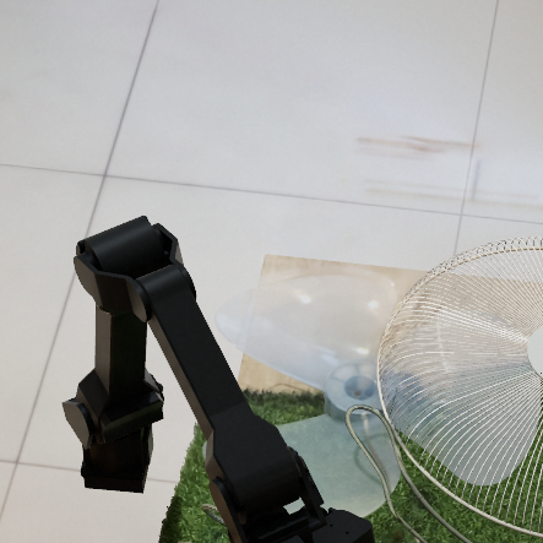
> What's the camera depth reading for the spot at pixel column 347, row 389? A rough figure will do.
8 ft.
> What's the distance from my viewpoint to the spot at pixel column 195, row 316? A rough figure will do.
7 ft.
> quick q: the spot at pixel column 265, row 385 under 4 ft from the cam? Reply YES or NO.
NO.
